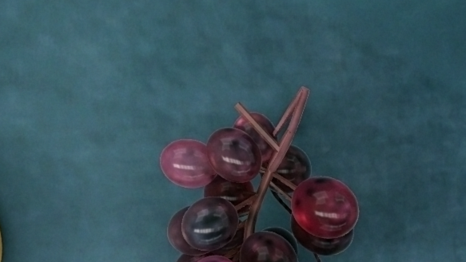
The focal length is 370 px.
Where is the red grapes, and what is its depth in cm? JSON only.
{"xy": [238, 154], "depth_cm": 12.2}
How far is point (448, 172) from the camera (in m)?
0.20
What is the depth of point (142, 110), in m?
0.19
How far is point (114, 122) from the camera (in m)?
0.19
